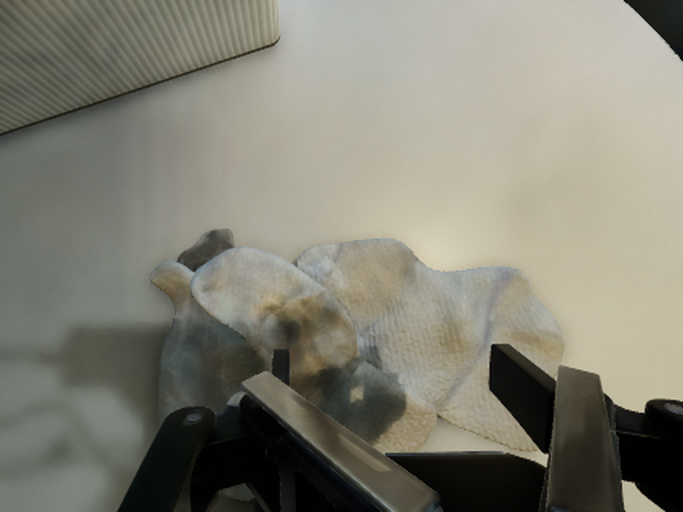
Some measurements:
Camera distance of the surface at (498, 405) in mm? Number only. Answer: 272
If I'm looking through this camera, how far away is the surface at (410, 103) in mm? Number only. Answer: 313
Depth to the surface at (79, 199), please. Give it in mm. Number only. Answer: 276
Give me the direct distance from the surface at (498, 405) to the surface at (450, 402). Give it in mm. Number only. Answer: 38
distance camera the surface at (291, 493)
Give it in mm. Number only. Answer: 80
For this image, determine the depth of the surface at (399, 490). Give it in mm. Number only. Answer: 63
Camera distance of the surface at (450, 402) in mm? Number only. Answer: 267
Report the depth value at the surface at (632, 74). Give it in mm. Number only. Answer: 334
